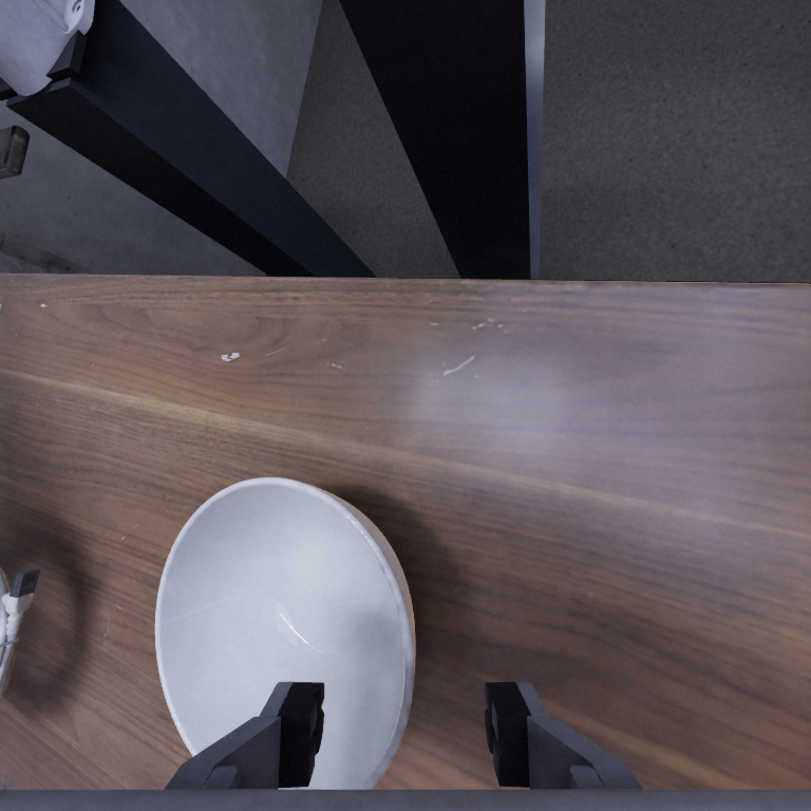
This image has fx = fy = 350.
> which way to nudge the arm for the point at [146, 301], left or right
left
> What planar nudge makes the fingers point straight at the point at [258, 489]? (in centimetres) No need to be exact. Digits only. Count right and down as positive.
-7, -6
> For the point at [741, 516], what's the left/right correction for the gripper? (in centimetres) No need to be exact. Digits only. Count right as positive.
15
